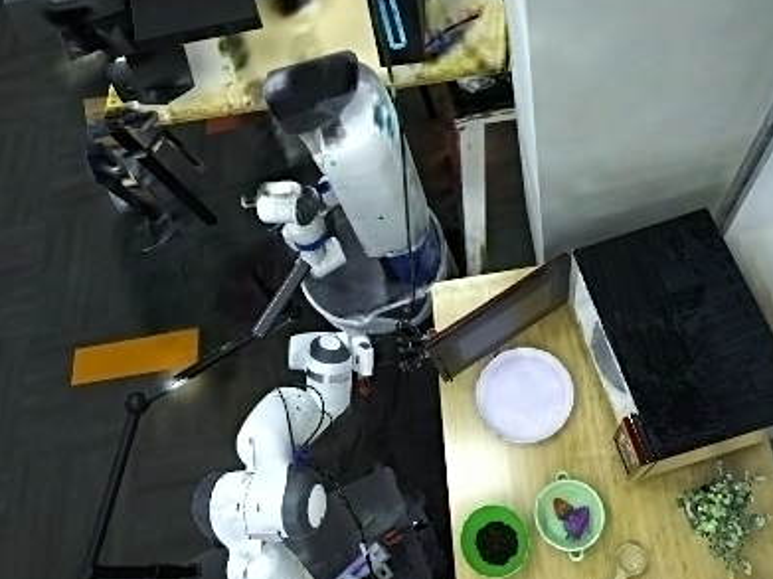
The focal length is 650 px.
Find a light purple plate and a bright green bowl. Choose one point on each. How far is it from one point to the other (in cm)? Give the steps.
Light purple plate: pixel (534, 386), depth ≈ 165.4 cm
Bright green bowl: pixel (483, 514), depth ≈ 153.1 cm
Gap in the image plane ≈ 31.9 cm
Depth gap = 165.4 − 153.1 = 12.3 cm
Distance = √(gap in the image plane² + depth gap²) = √(31.9² + 12.3²) = 34.2 cm
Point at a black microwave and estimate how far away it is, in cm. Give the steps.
Pixel: (698, 330)
Opposite edges: (554, 257), (667, 470)
Apparent span = √((667 − 554)² + (470 − 257)²) = 241 px
Actual span ≈ 50.4 cm
Distance = focal length × actual span / apparent span = 650 × 50.4 / 241 = 135.9 cm
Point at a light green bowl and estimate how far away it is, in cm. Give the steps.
Pixel: (544, 506)
Opposite edges: (539, 493), (598, 536)
Apparent span = √((598 − 539)² + (536 − 493)²) = 73 px
Actual span ≈ 15.9 cm
Distance = focal length × actual span / apparent span = 650 × 15.9 / 73 = 141.6 cm
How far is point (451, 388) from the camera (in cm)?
169.8
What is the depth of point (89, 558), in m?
1.329
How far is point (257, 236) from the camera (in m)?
2.995
